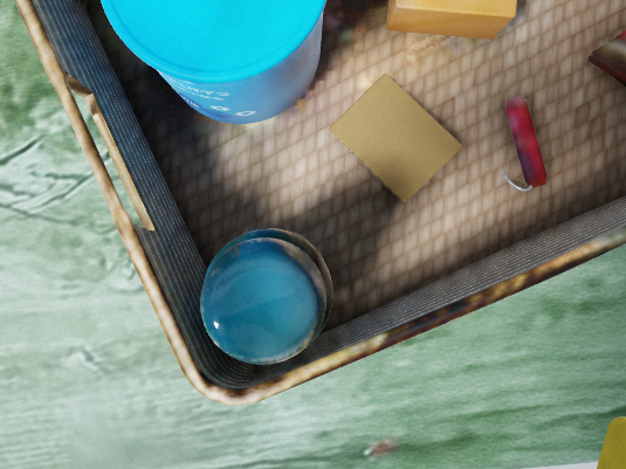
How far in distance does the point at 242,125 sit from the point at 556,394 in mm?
252

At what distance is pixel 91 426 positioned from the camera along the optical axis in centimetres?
39.2

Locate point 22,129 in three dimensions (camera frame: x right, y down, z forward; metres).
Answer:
(-0.180, -0.065, 0.391)

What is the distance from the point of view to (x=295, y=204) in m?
0.384

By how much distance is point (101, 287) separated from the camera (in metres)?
0.392

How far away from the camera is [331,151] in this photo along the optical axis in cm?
38.5

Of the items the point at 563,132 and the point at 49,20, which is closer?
the point at 49,20

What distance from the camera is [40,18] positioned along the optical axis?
267 millimetres

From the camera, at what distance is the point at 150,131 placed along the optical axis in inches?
15.10

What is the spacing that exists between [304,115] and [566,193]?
165 mm

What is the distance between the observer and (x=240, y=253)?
9.79 inches

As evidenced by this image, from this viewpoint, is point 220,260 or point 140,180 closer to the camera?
point 220,260

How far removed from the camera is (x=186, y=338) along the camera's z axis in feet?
0.893

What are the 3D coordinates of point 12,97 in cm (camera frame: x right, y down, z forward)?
(-18.7, -8.5, 39.1)

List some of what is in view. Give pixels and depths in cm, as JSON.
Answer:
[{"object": "orange block", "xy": [438, 0], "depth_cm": 34.5}, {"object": "slim red bar", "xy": [520, 112], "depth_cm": 37.7}, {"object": "flat tan block", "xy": [412, 132], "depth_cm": 37.8}]

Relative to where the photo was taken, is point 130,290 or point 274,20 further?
point 130,290

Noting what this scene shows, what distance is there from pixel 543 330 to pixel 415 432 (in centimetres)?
10.0

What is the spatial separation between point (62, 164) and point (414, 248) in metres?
0.223
